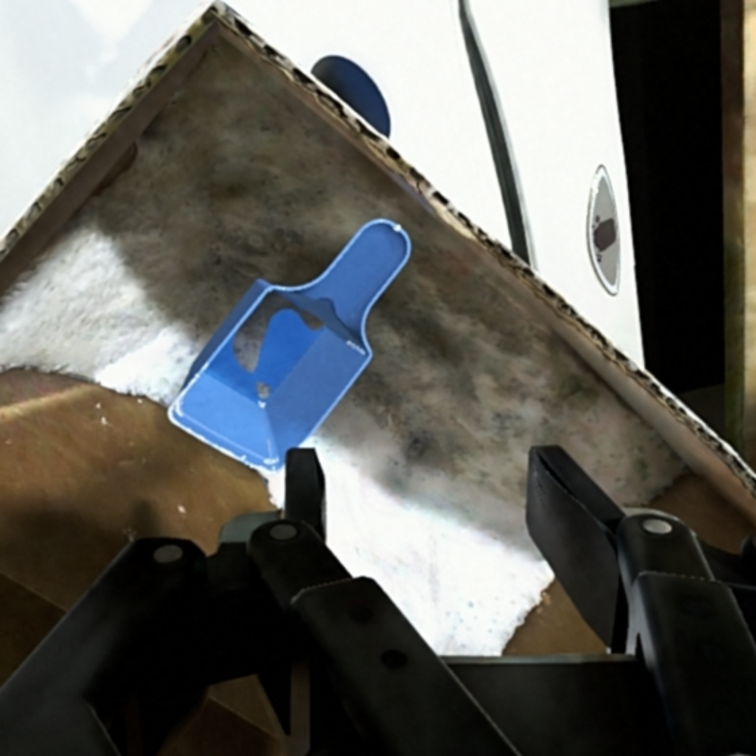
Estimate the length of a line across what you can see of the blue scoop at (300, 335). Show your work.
Actual size ≈ 12.9 cm
Endpoints: (215, 447), (388, 221)
Apparent size = √((388 − 215)² + (447 − 221)²) = 285 px
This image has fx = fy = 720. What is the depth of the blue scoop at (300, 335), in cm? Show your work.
Distance from the camera = focal length × actual size ÷ apparent size = 720 × 12.9 ÷ 285 = 32.6 cm
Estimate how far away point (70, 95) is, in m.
0.392
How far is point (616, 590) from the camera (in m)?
0.122
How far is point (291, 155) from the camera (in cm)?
30.7
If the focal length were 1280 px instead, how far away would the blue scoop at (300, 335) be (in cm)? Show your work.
Distance from the camera = focal length × actual size ÷ apparent size = 1280 × 12.9 ÷ 285 = 57.9 cm
